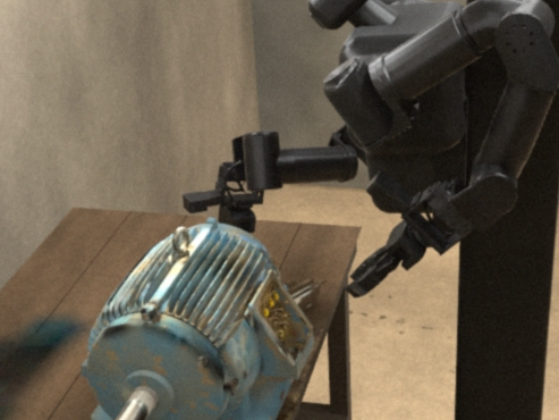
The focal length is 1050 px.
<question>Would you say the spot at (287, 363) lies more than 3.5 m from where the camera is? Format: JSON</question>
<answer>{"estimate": false}</answer>
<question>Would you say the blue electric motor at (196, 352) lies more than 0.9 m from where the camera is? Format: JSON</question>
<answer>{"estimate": true}</answer>
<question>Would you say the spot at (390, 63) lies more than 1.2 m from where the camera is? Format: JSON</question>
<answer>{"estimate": true}</answer>
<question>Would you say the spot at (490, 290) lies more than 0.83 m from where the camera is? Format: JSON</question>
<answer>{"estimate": true}</answer>
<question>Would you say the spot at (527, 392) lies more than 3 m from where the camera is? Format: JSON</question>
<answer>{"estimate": false}</answer>
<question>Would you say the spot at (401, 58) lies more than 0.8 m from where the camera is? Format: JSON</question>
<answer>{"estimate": true}</answer>
